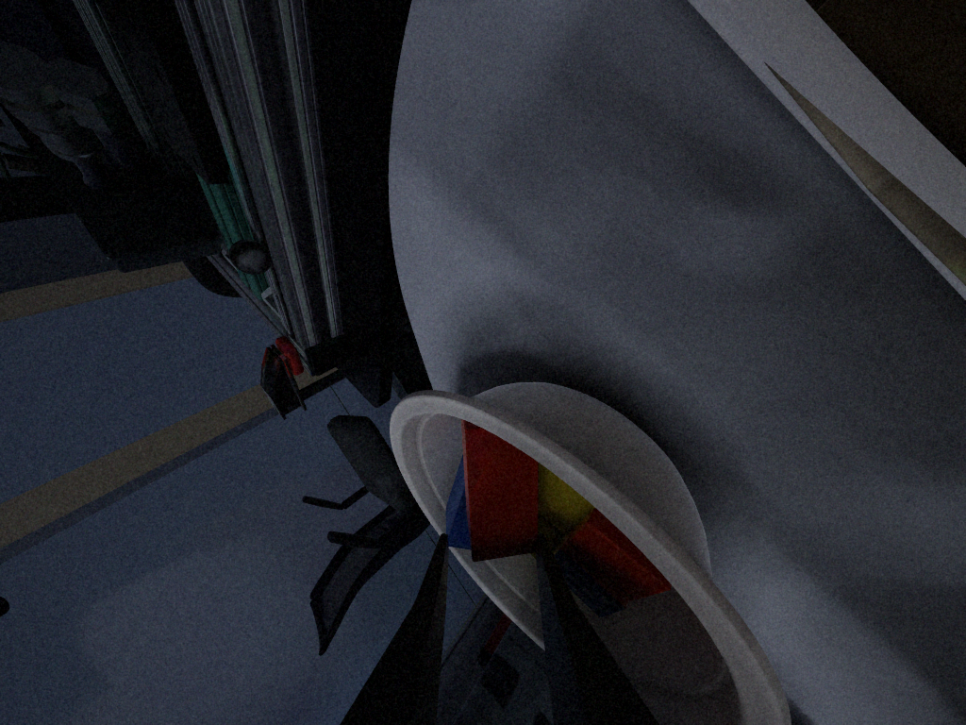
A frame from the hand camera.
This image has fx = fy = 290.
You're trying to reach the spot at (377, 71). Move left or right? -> left
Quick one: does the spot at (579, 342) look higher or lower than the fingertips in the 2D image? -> higher
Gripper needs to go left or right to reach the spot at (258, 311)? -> left
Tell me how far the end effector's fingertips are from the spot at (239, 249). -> 22.5 centimetres
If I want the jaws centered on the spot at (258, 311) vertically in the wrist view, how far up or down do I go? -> up 7.8 centimetres
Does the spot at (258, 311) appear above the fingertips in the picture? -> yes
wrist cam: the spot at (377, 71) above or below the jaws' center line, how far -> up 18.9 centimetres
